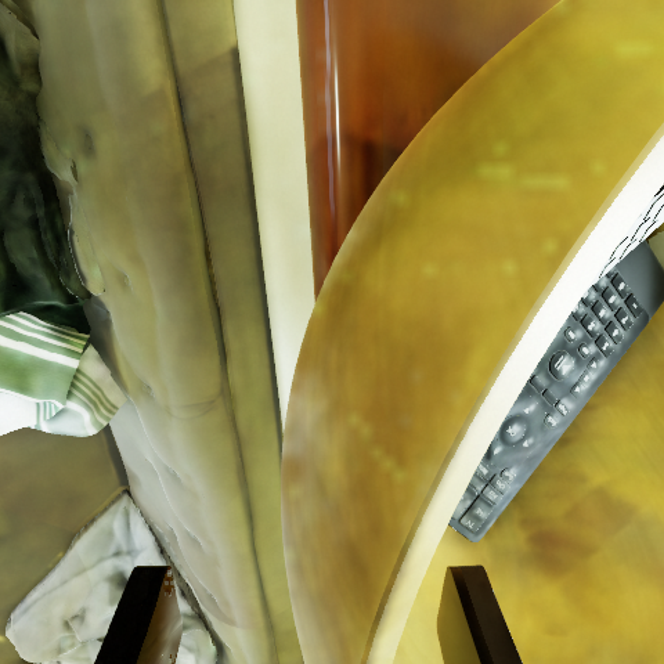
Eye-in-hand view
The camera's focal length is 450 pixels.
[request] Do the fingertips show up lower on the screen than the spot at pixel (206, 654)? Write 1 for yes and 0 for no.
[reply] 0
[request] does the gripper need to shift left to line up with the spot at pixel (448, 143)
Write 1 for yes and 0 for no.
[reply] 0
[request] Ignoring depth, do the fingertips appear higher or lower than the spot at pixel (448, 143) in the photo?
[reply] lower
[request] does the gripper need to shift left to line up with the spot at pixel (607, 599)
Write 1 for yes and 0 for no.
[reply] 0
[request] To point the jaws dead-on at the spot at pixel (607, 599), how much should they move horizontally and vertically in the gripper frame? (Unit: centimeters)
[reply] right 14, then down 12
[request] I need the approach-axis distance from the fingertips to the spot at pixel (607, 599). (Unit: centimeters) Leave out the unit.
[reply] 8
